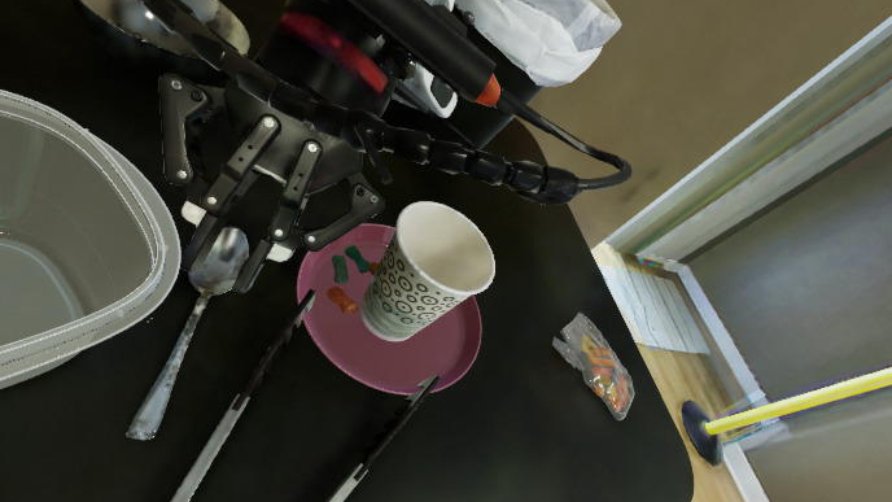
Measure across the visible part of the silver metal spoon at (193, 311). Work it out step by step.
Physical span: about 16.1 cm
Endpoints: (128, 438), (237, 227)
Span in the image = sqrt((237 - 128)^2 + (438 - 227)^2) = 237 px
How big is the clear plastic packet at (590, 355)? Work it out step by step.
Physical span: about 13.0 cm
Endpoints: (566, 327), (631, 402)
Span in the image = sqrt((631 - 566)^2 + (402 - 327)^2) = 99 px
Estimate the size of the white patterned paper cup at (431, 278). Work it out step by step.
Physical span: about 12.6 cm
Endpoints: (405, 339), (460, 214)
Span in the image = sqrt((460 - 405)^2 + (339 - 214)^2) = 137 px
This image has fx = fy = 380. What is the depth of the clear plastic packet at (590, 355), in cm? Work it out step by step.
Distance from the camera = focal length * physical span / span in the image = 380 * 13.0 / 99 = 49.9 cm
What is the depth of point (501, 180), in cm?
15.9
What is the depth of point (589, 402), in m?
0.49
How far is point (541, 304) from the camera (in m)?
0.54
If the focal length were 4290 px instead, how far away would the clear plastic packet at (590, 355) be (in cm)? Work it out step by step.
Distance from the camera = focal length * physical span / span in the image = 4290 * 13.0 / 99 = 563.3 cm
